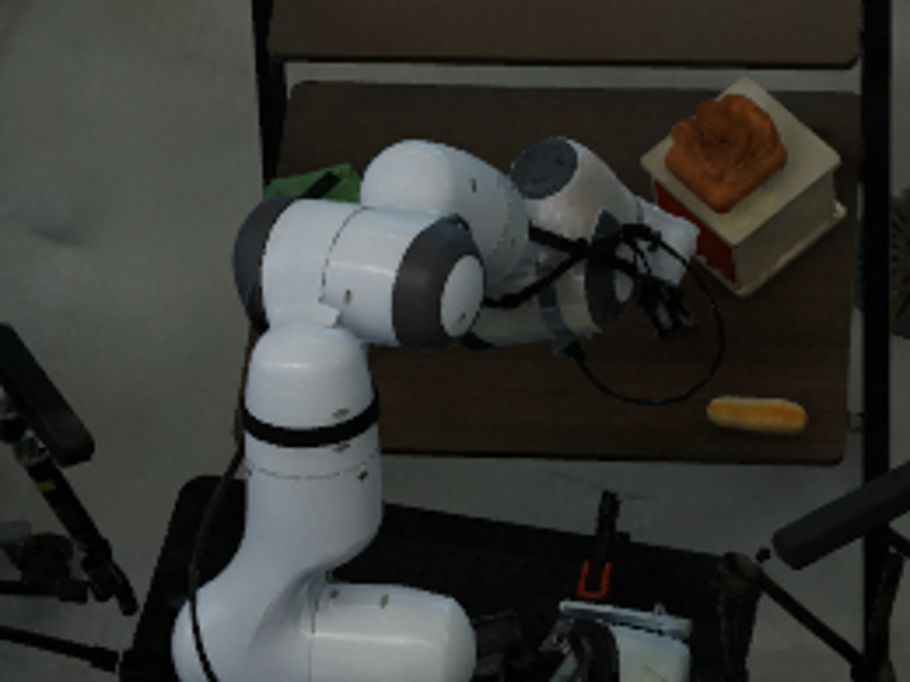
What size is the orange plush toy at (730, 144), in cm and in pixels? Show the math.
Physical span: about 11.5 cm
Endpoints: (683, 184), (769, 112)
Apparent span = sqrt((769 - 683)^2 + (184 - 112)^2) = 112 px
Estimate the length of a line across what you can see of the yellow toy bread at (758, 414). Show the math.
Physical span: about 10.2 cm
Endpoints: (707, 411), (807, 418)
Apparent span = sqrt((807 - 707)^2 + (418 - 411)^2) = 100 px
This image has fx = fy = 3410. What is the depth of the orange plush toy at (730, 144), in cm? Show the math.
Distance = focal length * physical span / apparent span = 3410 * 11.5 / 112 = 350.1 cm
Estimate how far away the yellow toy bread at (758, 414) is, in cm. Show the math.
Distance = focal length * physical span / apparent span = 3410 * 10.2 / 100 = 347.8 cm
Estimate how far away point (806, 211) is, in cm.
352.9
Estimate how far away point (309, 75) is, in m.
4.61
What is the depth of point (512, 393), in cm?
349.3
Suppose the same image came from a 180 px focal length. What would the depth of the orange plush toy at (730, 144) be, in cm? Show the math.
Distance = focal length * physical span / apparent span = 180 * 11.5 / 112 = 18.5 cm
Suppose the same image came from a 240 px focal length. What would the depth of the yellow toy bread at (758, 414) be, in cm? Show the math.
Distance = focal length * physical span / apparent span = 240 * 10.2 / 100 = 24.5 cm
